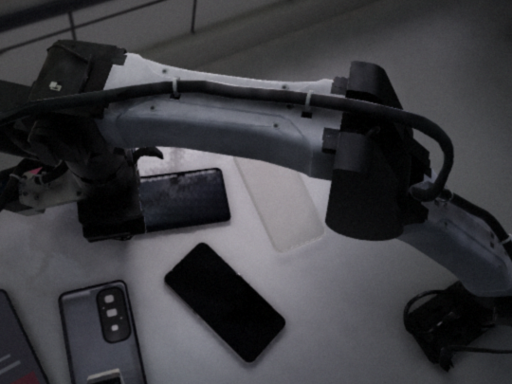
width check, the black screened phone @ x=230, y=314 vs 0.035 metres: is it wider
(yes/no)
Answer:
Yes
Check the length of the black screened phone @ x=230, y=314. I need it in m. No need to be exact. Reply in plain English.
Answer:
It's 0.15 metres long.
How far do you reckon the grey phone @ x=6, y=345 is from the black screened phone @ x=230, y=314? I need it in m. No need to be exact. Reply in plain English.
Answer:
They're about 0.25 metres apart.
